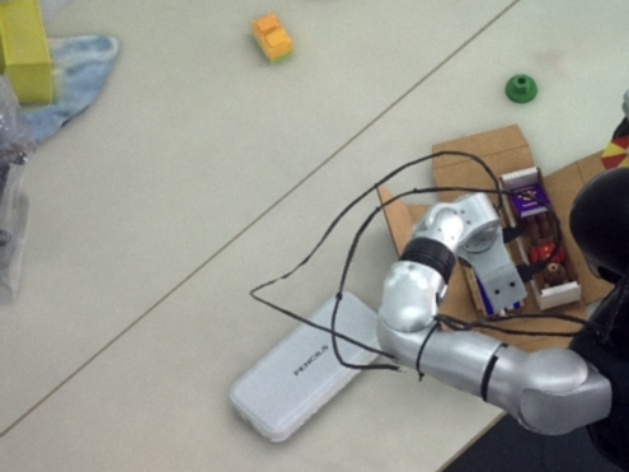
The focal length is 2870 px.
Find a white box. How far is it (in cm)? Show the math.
Location: (273, 396)
Edges: (267, 354), (317, 410)
Size in pixels = √((317 − 267)² + (410 − 354)²) = 75 px
Real size ≈ 9.1 cm
Distance from the camera = focal length × real size ÷ size in pixels = 2870 × 9.1 ÷ 75 = 348.2 cm
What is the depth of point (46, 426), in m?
3.439
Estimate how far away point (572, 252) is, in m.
3.527
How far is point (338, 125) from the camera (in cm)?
364.1
